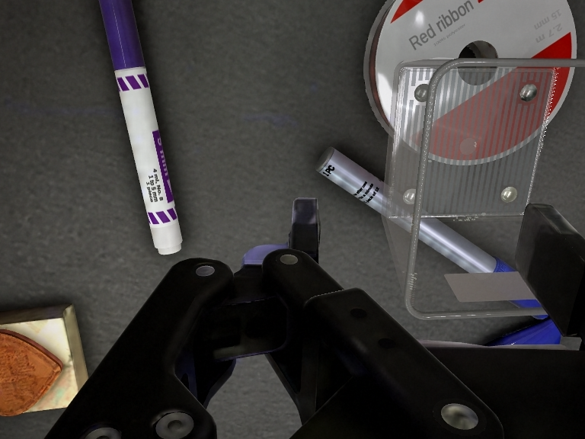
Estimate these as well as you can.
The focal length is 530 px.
what is distance of the surface at (275, 27) to the camera
=> About 26.3 centimeters
what is distance of the marker located at (364, 192) to the camera
=> About 27.4 centimeters
what is distance of the surface at (366, 225) to the camera
=> About 29.6 centimeters
what is distance of the surface at (312, 73) to the camera
=> About 27.1 centimeters
what is distance of the surface at (220, 274) to the camera
=> About 11.6 centimeters
what is distance of the surface at (7, 126) to the camera
=> About 26.2 centimeters
